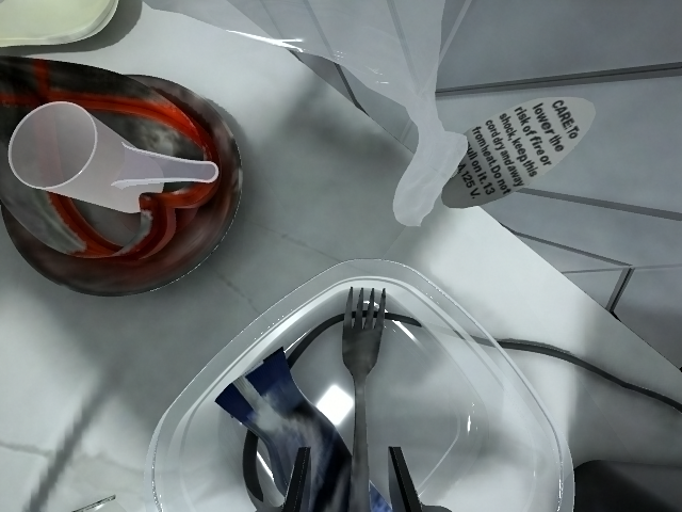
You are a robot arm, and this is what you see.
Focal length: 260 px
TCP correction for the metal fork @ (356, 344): 0.6 centimetres to the right / 4.5 centimetres up
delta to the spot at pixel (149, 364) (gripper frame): 12.7 centimetres to the left / 3.2 centimetres up / 4.1 centimetres forward
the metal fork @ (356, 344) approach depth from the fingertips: 4.0 centimetres
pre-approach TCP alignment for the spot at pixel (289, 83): 4.3 centimetres to the left / 23.1 centimetres up
